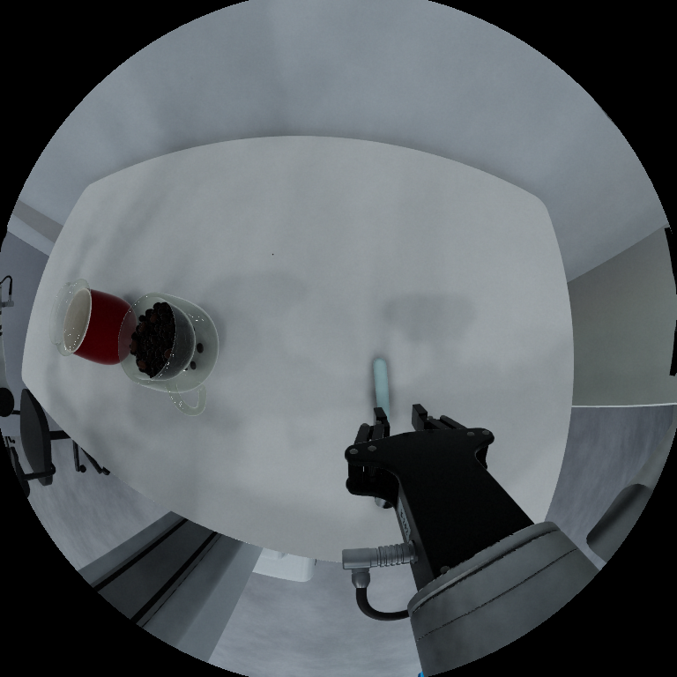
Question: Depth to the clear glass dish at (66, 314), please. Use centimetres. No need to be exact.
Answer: I'd estimate 16 centimetres.

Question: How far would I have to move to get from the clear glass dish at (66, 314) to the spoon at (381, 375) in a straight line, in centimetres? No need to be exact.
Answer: Around 39 centimetres.

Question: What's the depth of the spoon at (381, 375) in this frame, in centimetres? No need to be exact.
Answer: 22 centimetres, roughly.

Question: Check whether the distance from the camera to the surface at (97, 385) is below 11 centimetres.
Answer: no

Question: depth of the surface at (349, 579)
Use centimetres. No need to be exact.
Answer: That's 77 centimetres.

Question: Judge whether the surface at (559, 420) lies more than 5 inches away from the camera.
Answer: yes

